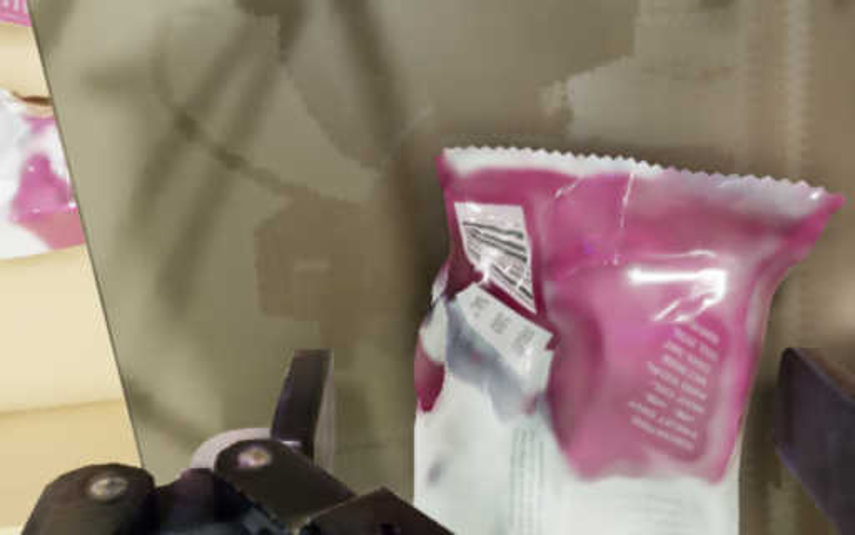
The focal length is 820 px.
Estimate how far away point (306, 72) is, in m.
0.159
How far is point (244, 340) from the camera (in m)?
0.175
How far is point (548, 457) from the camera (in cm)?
16.6
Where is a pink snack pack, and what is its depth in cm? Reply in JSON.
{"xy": [573, 412], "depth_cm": 15.9}
